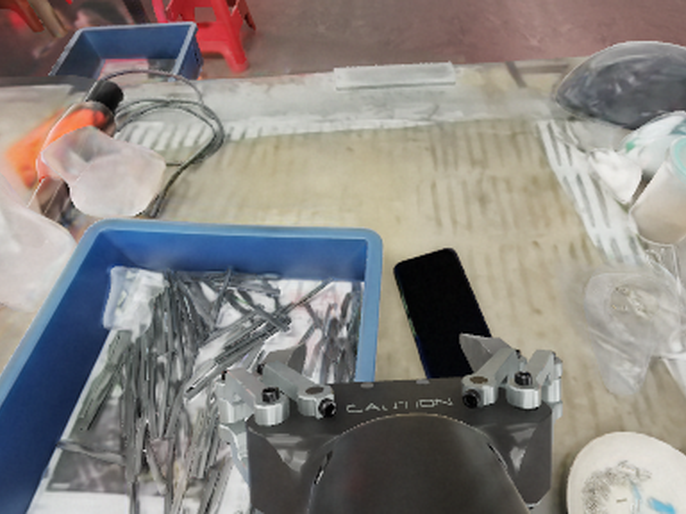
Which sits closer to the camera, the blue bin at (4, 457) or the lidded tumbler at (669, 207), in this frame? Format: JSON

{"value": "blue bin"}

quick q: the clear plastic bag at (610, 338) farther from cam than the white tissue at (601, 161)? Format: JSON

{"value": false}

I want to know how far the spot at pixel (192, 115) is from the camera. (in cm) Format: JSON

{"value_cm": 61.1}

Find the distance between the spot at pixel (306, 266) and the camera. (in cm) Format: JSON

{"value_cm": 41.7}

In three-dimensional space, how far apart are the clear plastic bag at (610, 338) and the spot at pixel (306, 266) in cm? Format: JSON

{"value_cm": 30.9}

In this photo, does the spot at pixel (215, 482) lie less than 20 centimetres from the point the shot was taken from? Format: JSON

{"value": false}

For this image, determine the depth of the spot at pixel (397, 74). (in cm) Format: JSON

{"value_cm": 62.6}

